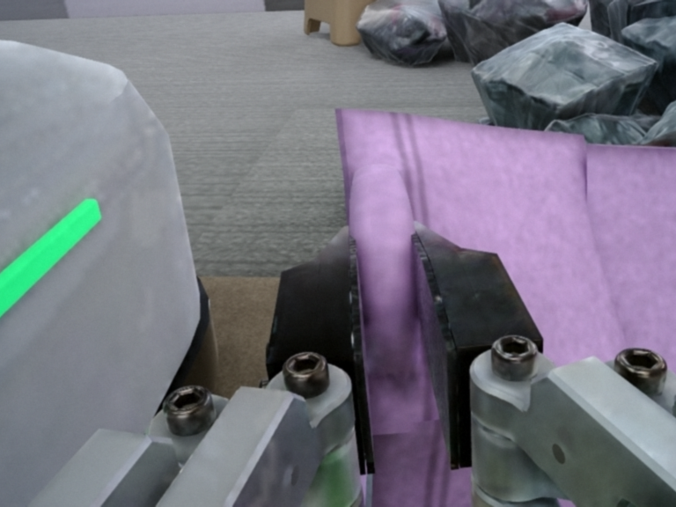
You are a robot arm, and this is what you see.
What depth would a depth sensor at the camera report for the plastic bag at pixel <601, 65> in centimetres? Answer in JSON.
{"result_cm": 80.5}
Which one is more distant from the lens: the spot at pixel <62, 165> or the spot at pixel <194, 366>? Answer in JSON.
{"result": "spot at pixel <194, 366>"}
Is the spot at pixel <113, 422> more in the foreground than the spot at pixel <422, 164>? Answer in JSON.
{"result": false}
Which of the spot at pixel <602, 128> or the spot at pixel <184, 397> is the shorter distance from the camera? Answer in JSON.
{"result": "spot at pixel <184, 397>"}
